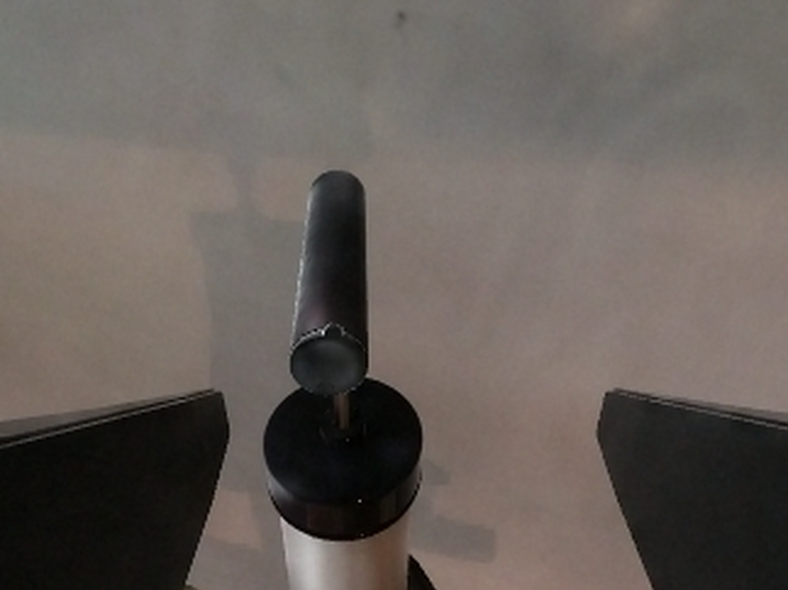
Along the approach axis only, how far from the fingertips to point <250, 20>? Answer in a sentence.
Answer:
Only counting the approach direction, point <250, 20> is forward of the fingertip plane by 13.0 centimeters.
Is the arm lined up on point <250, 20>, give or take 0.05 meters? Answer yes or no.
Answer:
No.
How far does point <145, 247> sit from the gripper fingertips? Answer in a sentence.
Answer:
Point <145, 247> sits 19.1 centimeters from the gripper's fingertips.
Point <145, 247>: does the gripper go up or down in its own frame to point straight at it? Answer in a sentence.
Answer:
To aim directly at point <145, 247>, the end effector must shift, in its own frame, down.
